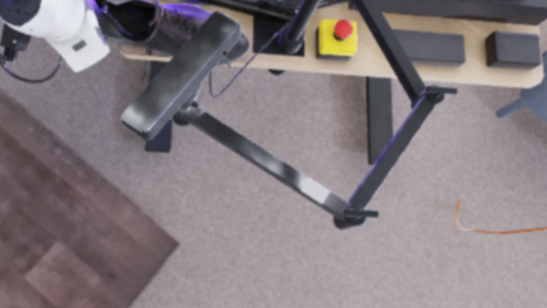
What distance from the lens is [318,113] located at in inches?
79.85

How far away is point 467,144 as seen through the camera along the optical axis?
2.12 metres

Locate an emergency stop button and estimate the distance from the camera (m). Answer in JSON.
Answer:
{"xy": [331, 46], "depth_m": 1.170}

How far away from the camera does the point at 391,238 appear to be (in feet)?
6.48

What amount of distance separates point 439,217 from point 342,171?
1.210 ft

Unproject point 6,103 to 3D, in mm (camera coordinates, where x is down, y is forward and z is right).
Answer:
(-165, 1821, -873)

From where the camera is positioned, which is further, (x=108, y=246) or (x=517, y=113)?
(x=517, y=113)

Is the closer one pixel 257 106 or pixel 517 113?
pixel 257 106

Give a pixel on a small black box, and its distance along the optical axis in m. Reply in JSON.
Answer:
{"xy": [522, 47], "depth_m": 1.267}

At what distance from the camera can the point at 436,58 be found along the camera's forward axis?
123.7cm

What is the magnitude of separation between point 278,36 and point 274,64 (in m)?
0.06

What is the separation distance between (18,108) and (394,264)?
1.34 meters

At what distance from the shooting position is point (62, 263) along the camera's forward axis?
1.74 m

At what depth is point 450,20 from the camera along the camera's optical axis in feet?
4.28

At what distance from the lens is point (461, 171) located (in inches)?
82.11

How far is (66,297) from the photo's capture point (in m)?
1.72

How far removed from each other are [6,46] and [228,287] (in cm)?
115.9

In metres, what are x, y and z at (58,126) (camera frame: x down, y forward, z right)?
(-0.089, 1.831, -0.701)

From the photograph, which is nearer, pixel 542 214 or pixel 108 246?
pixel 108 246
